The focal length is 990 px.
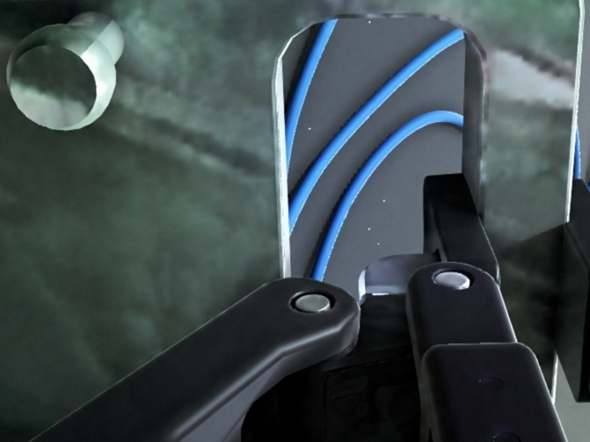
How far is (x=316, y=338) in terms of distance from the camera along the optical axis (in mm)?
116

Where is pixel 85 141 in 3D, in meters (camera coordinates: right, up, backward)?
(-0.031, 0.012, -0.147)

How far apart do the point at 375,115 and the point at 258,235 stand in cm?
37.8

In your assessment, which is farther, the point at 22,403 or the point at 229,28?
the point at 22,403

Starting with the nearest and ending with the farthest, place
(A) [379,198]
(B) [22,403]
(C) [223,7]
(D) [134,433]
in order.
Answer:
(D) [134,433]
(C) [223,7]
(B) [22,403]
(A) [379,198]

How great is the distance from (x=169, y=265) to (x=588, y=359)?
0.06 m

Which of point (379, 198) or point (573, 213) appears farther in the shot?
point (379, 198)

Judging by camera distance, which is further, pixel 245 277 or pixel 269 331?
pixel 245 277

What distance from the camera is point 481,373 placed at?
0.327ft

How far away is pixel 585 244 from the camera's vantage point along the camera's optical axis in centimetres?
14.3

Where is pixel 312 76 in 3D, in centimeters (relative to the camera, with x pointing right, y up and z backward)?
(0.8, 6.9, -47.3)

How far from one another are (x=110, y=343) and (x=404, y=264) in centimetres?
5.1

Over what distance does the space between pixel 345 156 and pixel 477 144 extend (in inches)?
14.23

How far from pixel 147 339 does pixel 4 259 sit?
0.03 meters

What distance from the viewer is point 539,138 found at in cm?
14.5

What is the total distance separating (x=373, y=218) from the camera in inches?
21.52

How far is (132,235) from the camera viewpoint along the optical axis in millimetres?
153

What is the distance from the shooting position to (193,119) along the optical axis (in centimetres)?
14.5

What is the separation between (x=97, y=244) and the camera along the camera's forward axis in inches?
6.06

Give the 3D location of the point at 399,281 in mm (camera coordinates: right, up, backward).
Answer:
(15, -9, -139)

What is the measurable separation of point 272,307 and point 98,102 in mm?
33

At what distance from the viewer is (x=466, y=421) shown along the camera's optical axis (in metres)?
0.09

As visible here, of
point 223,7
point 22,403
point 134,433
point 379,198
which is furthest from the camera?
point 379,198
